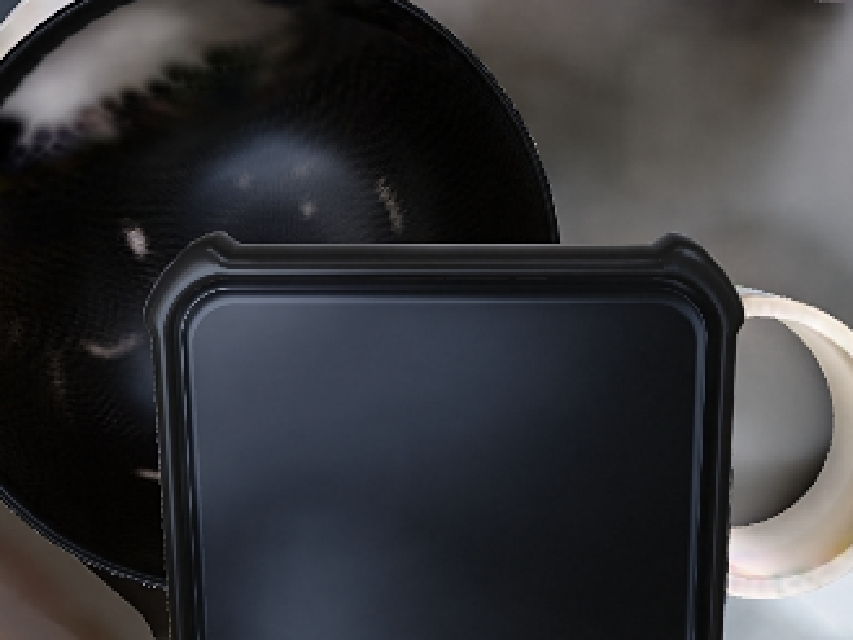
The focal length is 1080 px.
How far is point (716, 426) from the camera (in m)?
0.148
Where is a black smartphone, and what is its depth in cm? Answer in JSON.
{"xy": [442, 594], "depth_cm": 15.4}
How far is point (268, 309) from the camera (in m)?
0.146
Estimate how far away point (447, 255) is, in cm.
14.5
